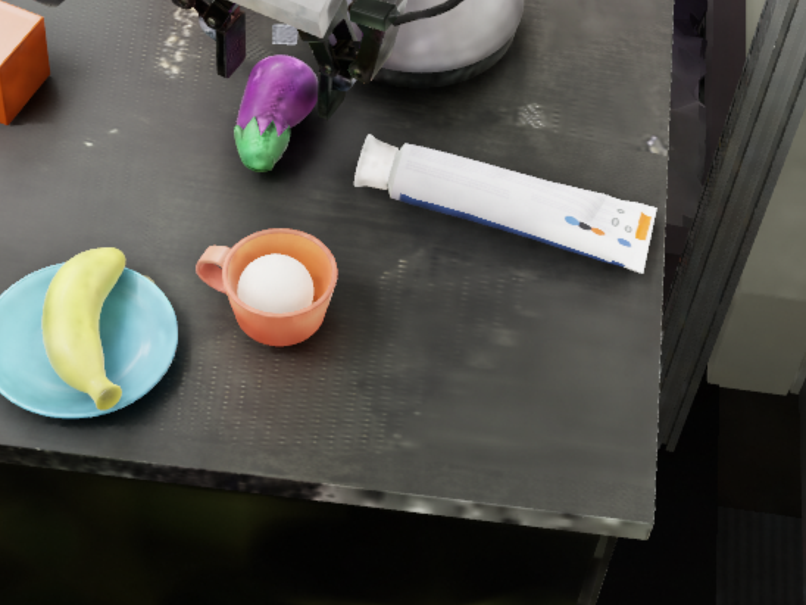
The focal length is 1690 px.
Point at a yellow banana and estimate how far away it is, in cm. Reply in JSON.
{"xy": [63, 324], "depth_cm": 85.6}
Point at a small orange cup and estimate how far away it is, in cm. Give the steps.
Position in the image: (312, 253)
Opposite edges: (244, 238), (317, 329)
Size in pixels = √((317 − 244)² + (329 − 238)²) = 117 px
Real size ≈ 6.2 cm
Distance from the camera = focal length × real size ÷ size in pixels = 1690 × 6.2 ÷ 117 = 89.6 cm
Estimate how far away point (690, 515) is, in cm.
175.7
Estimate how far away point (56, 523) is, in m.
0.916
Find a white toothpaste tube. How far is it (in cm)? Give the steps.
Position in the image: (439, 171)
Opposite edges: (391, 166), (649, 240)
Size in pixels = √((649 − 391)² + (240 − 166)²) = 268 px
Real size ≈ 15.5 cm
Distance from the camera = focal length × real size ÷ size in pixels = 1690 × 15.5 ÷ 268 = 97.7 cm
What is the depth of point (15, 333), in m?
0.881
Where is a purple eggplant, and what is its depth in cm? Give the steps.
Position in the image: (272, 87)
Opposite edges: (239, 154), (301, 60)
Size in pixels = √((301 − 239)² + (154 − 60)²) = 113 px
Real size ≈ 6.8 cm
Distance from the camera = focal length × real size ÷ size in pixels = 1690 × 6.8 ÷ 113 = 101.7 cm
